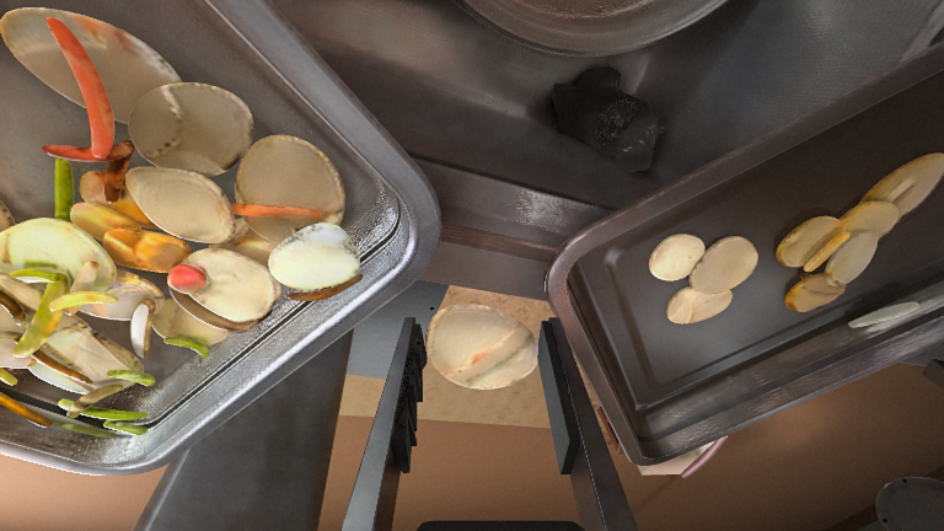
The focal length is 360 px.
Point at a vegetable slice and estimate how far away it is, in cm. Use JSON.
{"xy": [509, 354], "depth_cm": 14.2}
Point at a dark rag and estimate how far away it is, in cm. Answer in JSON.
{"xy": [591, 95], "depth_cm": 39.6}
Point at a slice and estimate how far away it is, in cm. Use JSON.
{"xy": [795, 252], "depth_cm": 23.9}
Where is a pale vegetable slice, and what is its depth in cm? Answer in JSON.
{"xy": [64, 355], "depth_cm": 18.6}
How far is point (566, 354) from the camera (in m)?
0.120
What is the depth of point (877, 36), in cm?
21.6
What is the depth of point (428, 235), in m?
0.147
